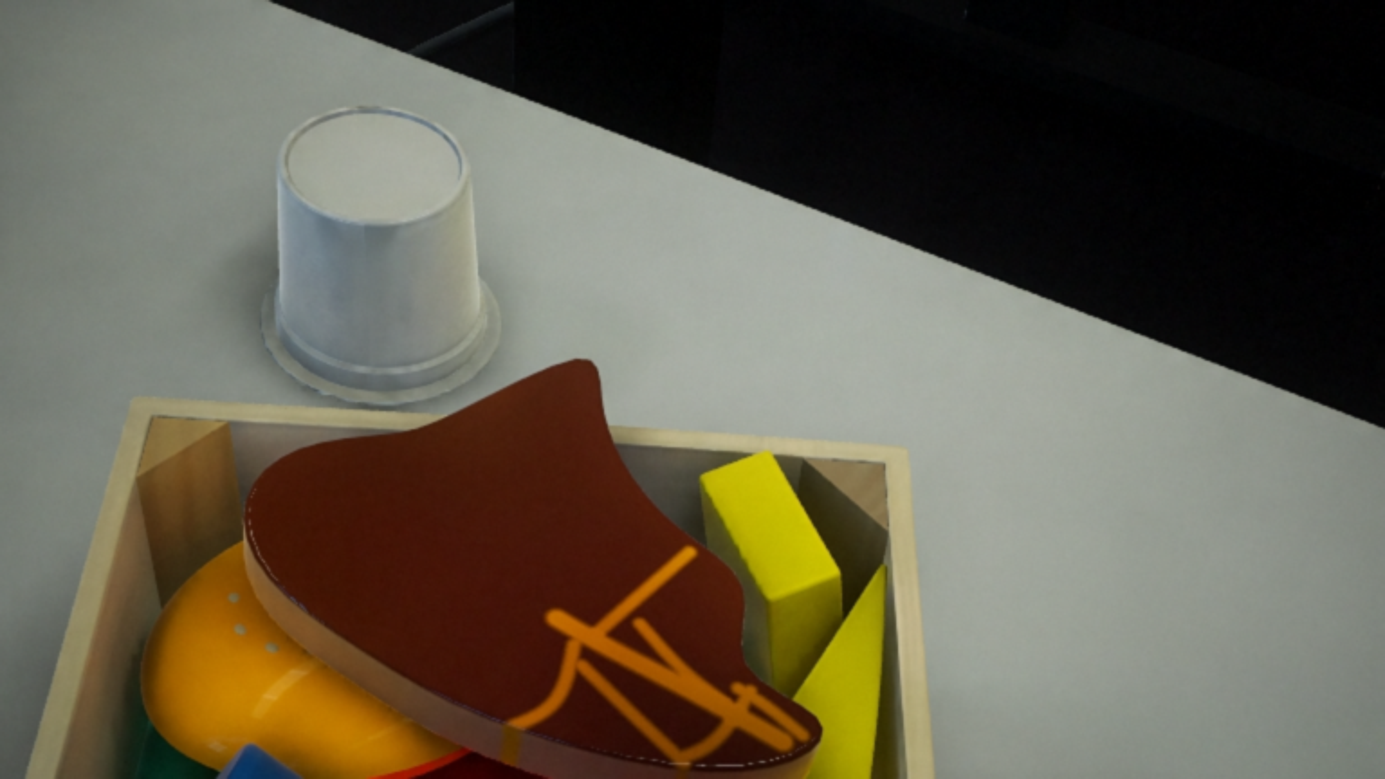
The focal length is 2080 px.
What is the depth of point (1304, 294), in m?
1.615
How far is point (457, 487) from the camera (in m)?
0.322
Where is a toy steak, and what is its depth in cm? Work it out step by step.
Position in the image: (440, 545)
Opposite edges: (400, 713), (678, 526)
Span in pixels = √((678 - 400)² + (713 - 526)²) = 335 px
Real span ≈ 5.2 cm
Distance = focal length · real span / span in pixels = 2080 · 5.2 / 335 = 32.3 cm
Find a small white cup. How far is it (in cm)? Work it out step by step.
Position in the image: (354, 220)
Opposite edges: (380, 106), (380, 405)
Span in pixels = 405 - 106 = 299 px
Real span ≈ 6.2 cm
Distance = focal length · real span / span in pixels = 2080 · 6.2 / 299 = 43.1 cm
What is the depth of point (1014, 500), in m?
0.429
